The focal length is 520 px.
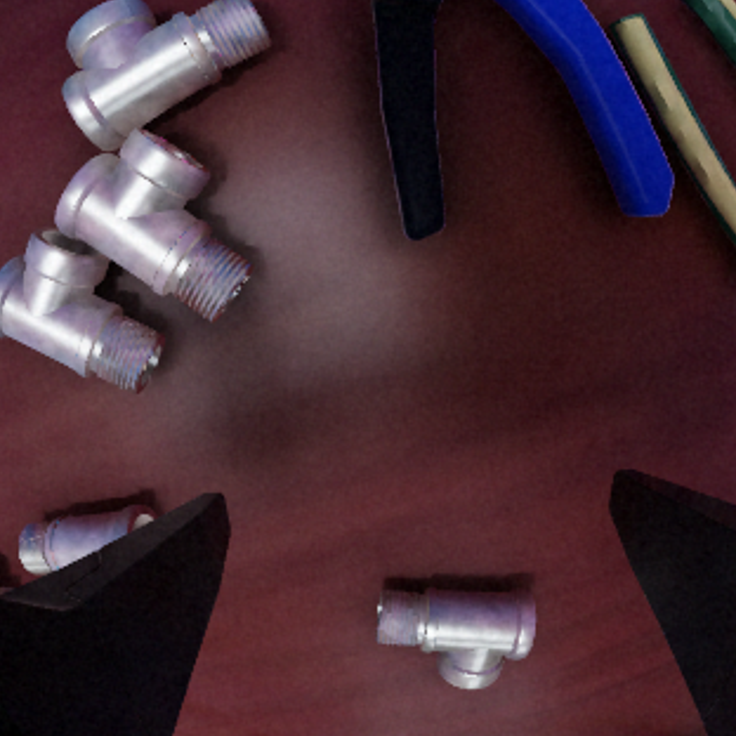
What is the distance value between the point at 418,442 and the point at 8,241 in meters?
0.150

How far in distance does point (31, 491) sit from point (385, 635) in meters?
0.140

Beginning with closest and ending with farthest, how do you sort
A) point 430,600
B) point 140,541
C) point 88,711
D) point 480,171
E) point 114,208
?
point 88,711 → point 140,541 → point 114,208 → point 480,171 → point 430,600

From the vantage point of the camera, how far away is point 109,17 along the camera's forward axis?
0.103 metres

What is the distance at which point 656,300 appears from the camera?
0.149 metres

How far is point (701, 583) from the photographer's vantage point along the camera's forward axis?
0.233 ft

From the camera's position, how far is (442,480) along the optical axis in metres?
0.164

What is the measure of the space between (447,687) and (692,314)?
175 millimetres

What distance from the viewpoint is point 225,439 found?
0.160 m

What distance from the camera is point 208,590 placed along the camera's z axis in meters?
0.091

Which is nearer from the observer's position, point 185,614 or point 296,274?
point 185,614

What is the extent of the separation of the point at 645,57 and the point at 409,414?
0.129m

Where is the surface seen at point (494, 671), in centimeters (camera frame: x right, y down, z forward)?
(4.6, 10.6, 16.0)

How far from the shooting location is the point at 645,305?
14.9 cm

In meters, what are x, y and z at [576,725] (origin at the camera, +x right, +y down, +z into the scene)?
(0.107, 0.175, 0.203)

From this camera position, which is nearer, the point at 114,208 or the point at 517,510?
the point at 114,208

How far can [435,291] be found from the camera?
14.8 cm

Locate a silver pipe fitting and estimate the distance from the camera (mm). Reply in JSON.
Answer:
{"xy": [482, 628], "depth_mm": 155}
